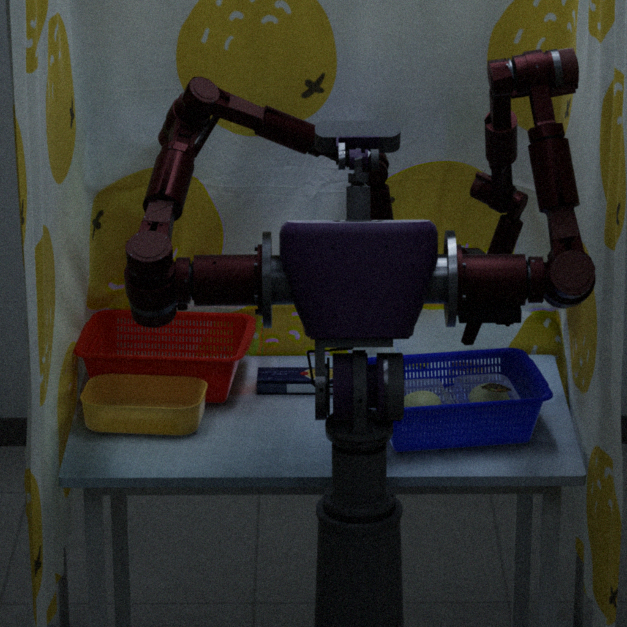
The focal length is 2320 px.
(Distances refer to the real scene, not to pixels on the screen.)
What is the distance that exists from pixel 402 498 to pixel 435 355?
1.377 metres

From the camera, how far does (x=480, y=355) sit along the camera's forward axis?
469.8 centimetres

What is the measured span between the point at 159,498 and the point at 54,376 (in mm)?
1515

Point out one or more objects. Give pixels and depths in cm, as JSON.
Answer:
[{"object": "yellow plastic tray", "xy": [144, 409], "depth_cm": 455.9}, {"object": "blue plastic basket", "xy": [519, 373], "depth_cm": 467.6}, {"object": "booth curtain", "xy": [46, 204], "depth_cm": 435.7}, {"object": "red plastic basket", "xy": [94, 341], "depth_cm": 483.1}, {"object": "blue spaghetti box", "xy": [297, 380], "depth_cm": 476.3}]

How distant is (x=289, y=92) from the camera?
15.634ft

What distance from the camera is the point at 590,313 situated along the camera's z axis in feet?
14.394

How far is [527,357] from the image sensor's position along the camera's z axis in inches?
183.75

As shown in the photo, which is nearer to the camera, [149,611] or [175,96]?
[175,96]

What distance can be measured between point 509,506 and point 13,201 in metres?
1.510

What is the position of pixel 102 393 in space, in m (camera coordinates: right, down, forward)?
(-0.428, 0.162, 4.715)

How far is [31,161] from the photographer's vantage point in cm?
415.9

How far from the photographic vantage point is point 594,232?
434.1 cm

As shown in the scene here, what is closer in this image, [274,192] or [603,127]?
[603,127]

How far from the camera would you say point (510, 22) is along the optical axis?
185.26 inches

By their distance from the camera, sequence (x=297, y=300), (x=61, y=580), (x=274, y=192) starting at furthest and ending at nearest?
(x=61, y=580), (x=274, y=192), (x=297, y=300)

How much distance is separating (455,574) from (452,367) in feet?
3.488

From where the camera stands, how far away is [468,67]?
15.560 ft

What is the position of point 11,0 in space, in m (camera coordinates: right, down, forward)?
(-0.504, -0.524, 3.888)
